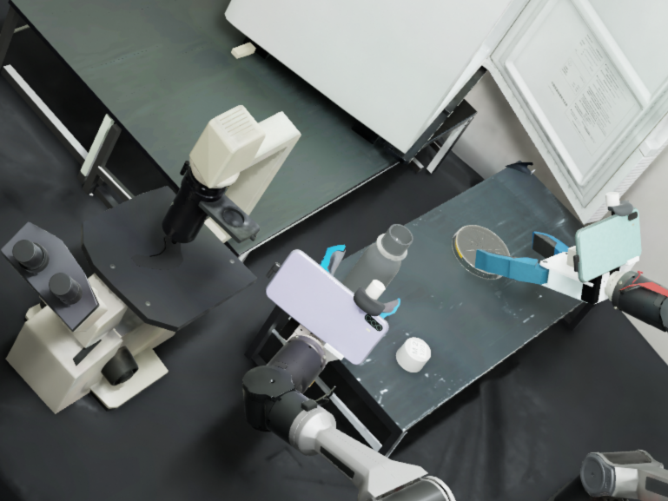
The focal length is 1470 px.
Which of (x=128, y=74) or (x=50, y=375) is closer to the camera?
(x=50, y=375)

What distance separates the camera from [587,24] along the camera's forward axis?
2.222 m

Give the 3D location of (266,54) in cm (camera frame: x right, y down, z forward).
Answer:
(-10.4, -30.1, 225.2)

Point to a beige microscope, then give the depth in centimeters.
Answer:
[76, 343], 185.9 centimeters

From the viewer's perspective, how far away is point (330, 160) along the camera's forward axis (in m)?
2.186

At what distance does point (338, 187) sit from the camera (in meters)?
2.157

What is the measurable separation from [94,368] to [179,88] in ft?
1.578

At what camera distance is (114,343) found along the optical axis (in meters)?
1.865

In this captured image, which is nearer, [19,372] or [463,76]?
[19,372]

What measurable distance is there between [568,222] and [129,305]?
2.691 feet

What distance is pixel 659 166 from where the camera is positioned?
2336 mm

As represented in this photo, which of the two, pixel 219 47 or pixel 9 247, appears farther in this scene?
pixel 219 47

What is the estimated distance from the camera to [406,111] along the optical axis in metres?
2.147

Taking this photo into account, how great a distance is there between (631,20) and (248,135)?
28.69 inches

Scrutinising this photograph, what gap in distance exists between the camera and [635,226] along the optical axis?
2.052m

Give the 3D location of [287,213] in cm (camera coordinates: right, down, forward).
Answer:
(-6.6, -5.3, 207.9)

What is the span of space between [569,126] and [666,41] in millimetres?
233

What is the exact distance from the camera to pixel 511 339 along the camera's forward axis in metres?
2.121
